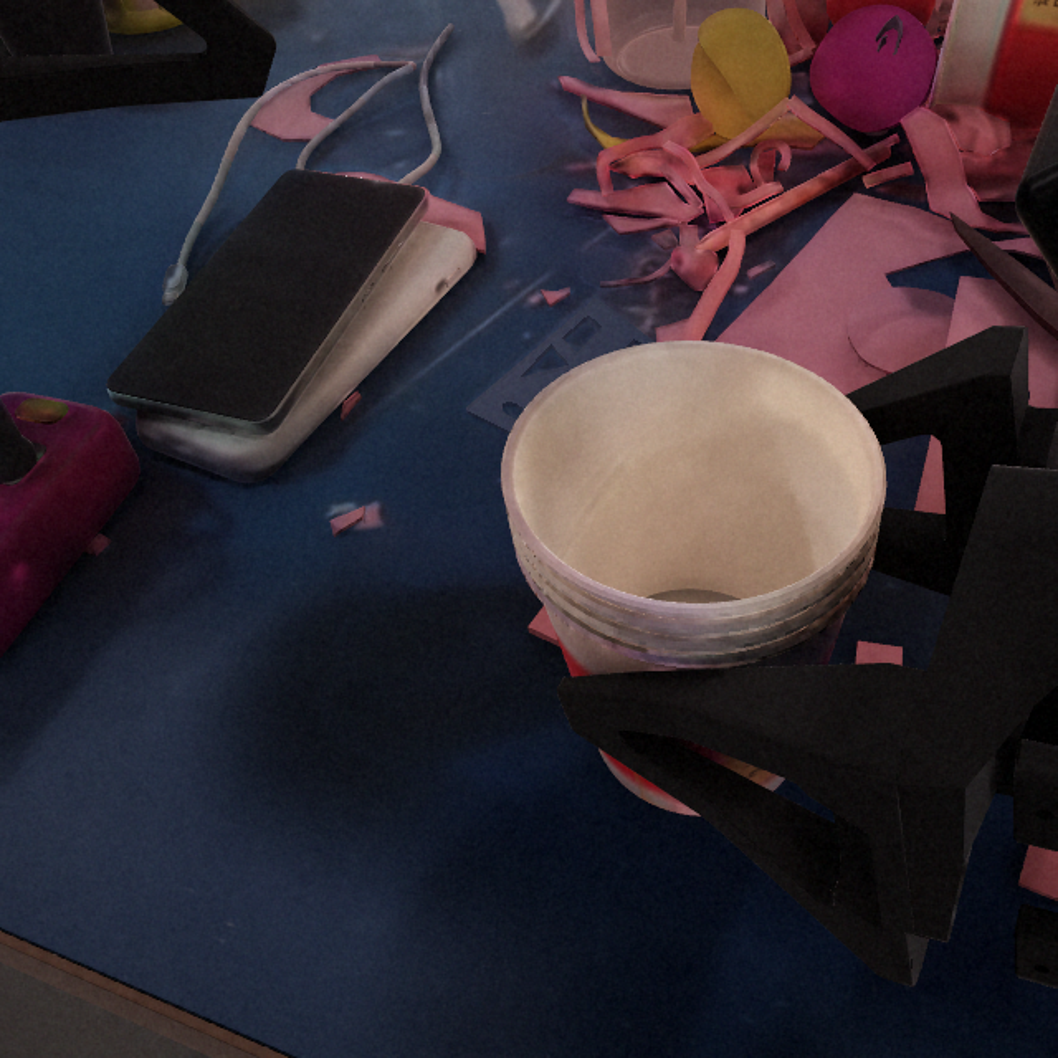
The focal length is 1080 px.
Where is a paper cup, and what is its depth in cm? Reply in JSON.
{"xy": [663, 486], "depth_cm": 25.5}
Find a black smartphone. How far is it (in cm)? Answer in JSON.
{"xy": [309, 275], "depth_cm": 43.5}
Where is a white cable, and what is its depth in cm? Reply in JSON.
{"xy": [433, 156], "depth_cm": 51.4}
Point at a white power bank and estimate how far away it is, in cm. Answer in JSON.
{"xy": [374, 329], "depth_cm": 42.2}
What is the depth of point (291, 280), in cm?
43.3
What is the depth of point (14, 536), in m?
0.34
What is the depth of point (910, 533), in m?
0.25
